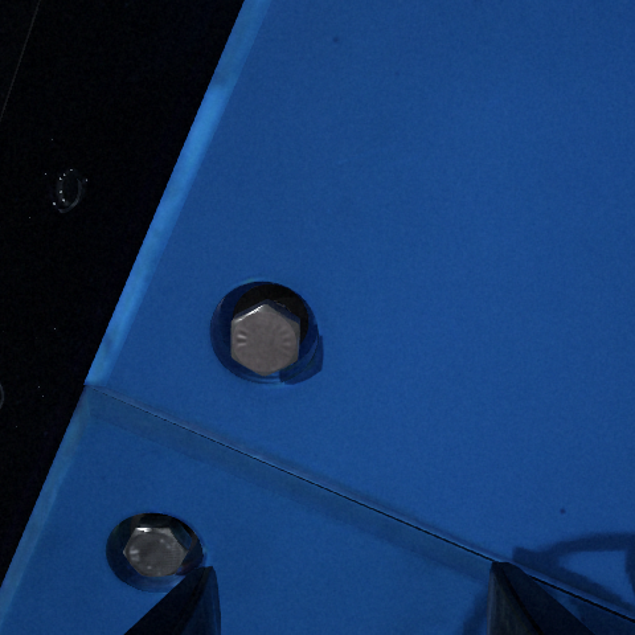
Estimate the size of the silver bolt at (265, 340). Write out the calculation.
Physical size ≈ 2.7 cm
Edge pixels: (265, 300), (265, 375)
Apparent size = 375 - 300 = 75 px
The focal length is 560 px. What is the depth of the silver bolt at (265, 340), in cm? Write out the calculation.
Distance = focal length · physical size / apparent size = 560 · 2.7 / 75 = 20.2 cm
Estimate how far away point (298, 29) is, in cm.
17.9
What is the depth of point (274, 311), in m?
0.19
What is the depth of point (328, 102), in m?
0.19
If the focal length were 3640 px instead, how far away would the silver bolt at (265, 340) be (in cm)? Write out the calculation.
Distance = focal length · physical size / apparent size = 3640 · 2.7 / 75 = 131.0 cm
